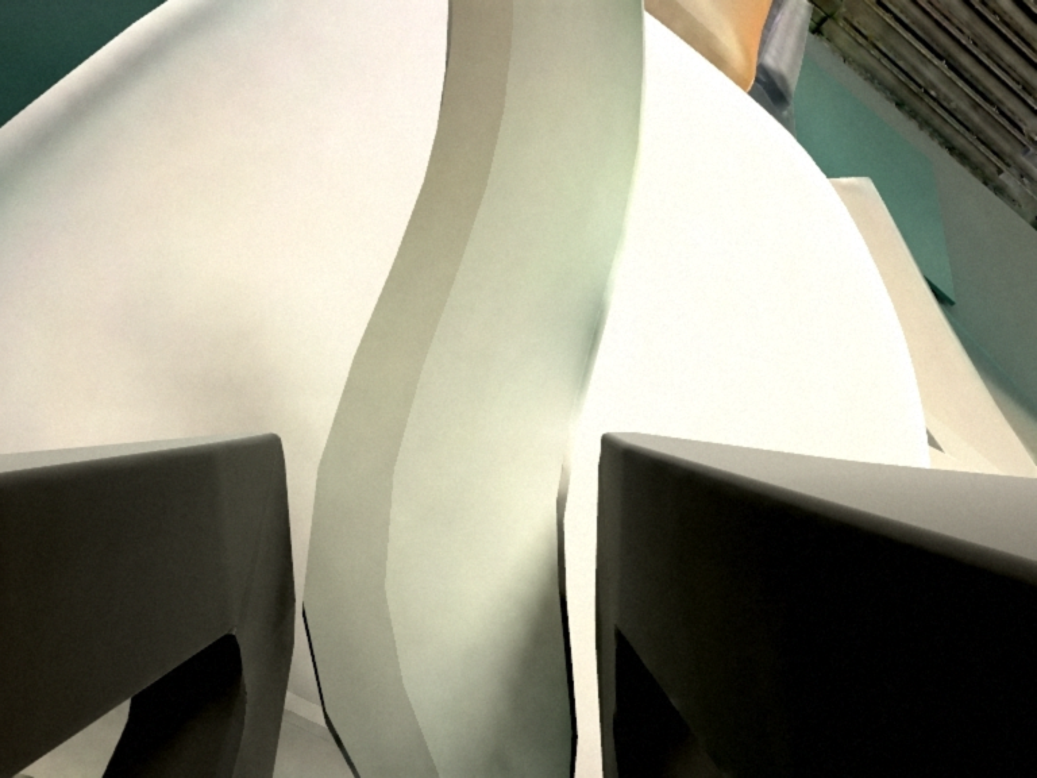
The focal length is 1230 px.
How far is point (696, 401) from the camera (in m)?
0.19
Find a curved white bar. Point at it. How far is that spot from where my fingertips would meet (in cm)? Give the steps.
Where the fingertips would meet: at (444, 530), depth ~ 7.9 cm
Curved white bar: at (451, 376), depth ~ 7.8 cm
Ahead = object depth - fingertip depth = 7.8 - 7.9 = -0.1 cm
Right of the fingertips ~ 0.1 cm
Down from the fingertips ~ -1.0 cm
Total distance = sqrt(ahead**2 + right**2 + down**2) = sqrt((-0.1)**2 + 0.1**2 + (-1.0)**2) = 1.0 cm
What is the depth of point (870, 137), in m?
0.83
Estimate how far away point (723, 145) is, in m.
0.26
